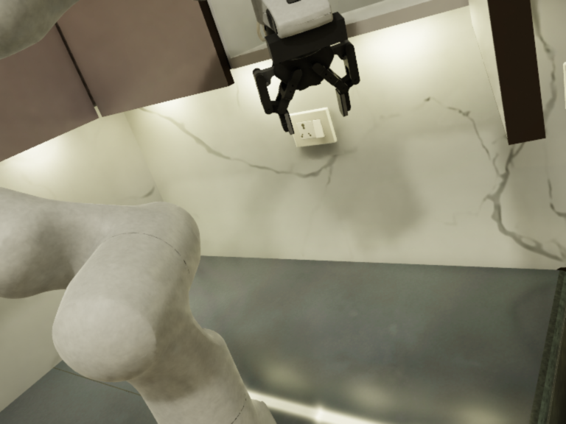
The spot at pixel (266, 82) appears at a camera distance of 65 cm.
The depth of the spot at pixel (236, 197) is 147 cm.
Relative to the camera, the spot at pixel (422, 54) sits at a depth of 98 cm.
Taking depth into account, the spot at pixel (249, 383) and the spot at pixel (12, 111) are 73 cm apart.
From the lens, the spot at pixel (12, 111) is about 97 cm away.
In this photo, of the spot at pixel (301, 179) and the spot at pixel (249, 383), the one closer to the camera is the spot at pixel (249, 383).
The image puts the spot at pixel (297, 72) at a depth of 64 cm.
In the real scene, the spot at pixel (297, 72) and the spot at pixel (266, 82) are separated by 4 cm, point to point.
